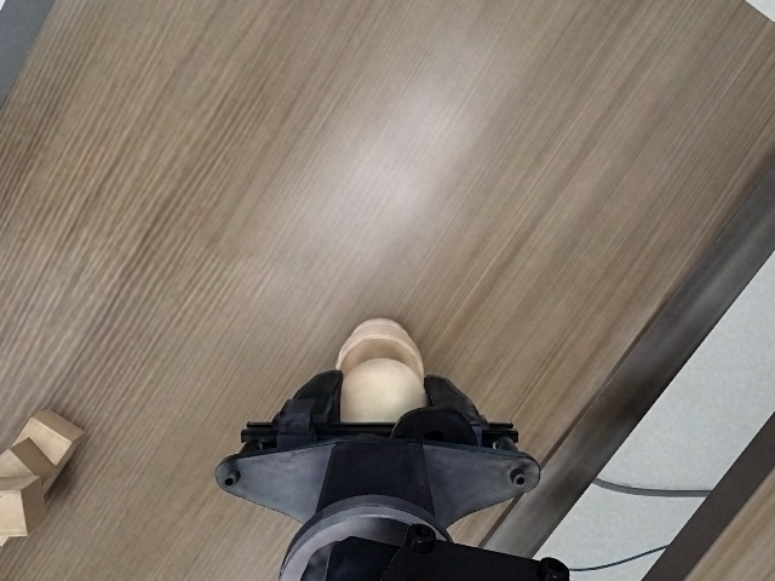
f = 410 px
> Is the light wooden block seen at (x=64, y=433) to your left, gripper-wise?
Yes.
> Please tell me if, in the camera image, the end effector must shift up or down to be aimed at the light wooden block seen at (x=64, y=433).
Down.
